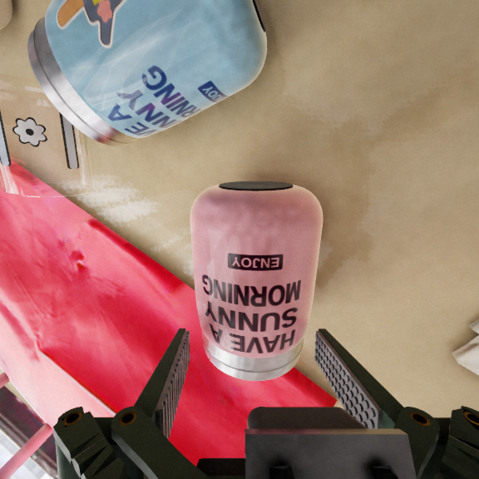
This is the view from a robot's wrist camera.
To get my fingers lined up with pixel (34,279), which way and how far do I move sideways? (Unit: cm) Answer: 26.4 left
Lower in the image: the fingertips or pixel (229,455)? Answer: pixel (229,455)
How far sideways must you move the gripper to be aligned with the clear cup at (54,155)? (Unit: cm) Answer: 15.7 left
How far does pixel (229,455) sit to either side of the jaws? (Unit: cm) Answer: 1.6 left
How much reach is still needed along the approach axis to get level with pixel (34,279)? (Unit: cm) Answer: 12.2
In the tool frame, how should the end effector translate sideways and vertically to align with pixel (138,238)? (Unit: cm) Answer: 11.3 left, 6.6 up
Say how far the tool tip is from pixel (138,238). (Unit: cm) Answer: 15.4
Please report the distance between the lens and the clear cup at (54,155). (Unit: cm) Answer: 18.7
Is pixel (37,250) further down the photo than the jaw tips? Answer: no
